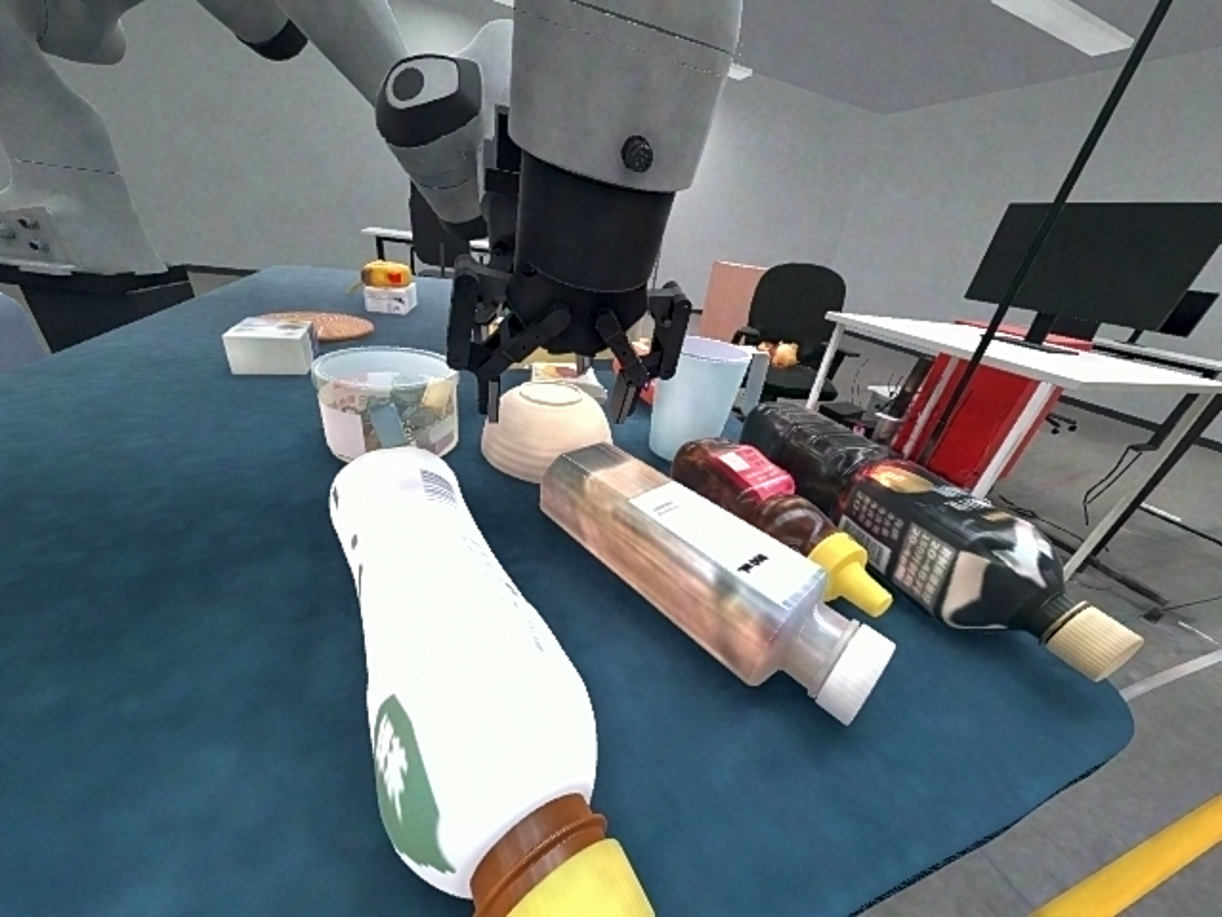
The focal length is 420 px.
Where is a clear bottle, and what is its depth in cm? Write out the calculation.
Pixel: (652, 528)
Opposite edges: (542, 476), (838, 658)
Span in the image = sqrt((838 - 542)^2 + (658 - 476)^2) = 347 px
True span: about 17.9 cm
Depth = focal length * true span / span in the image = 420 * 17.9 / 347 = 21.7 cm
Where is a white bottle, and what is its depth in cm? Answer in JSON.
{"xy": [478, 803], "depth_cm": 10.4}
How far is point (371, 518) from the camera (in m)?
0.19
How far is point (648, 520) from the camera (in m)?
0.23
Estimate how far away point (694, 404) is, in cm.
36.1
